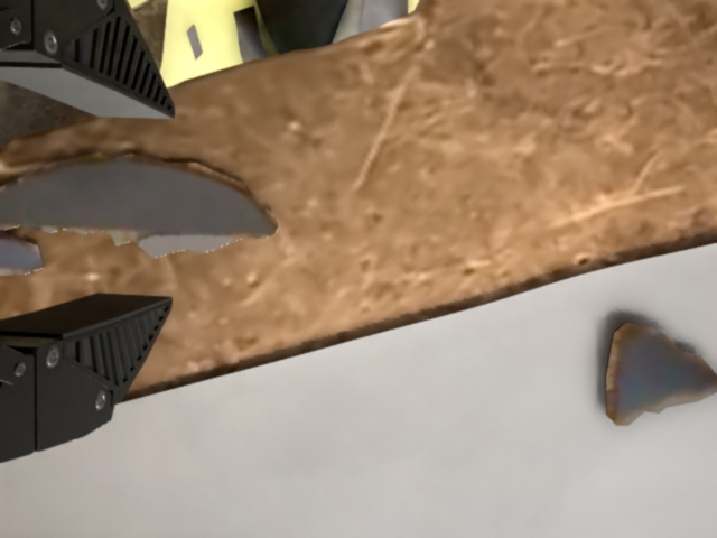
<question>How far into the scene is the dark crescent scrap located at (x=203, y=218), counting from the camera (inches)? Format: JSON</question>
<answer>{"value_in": 8.9}</answer>
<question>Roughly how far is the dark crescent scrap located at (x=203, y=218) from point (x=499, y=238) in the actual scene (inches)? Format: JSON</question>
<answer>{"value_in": 4.7}</answer>
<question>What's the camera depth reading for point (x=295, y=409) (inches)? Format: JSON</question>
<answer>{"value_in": 9.2}</answer>
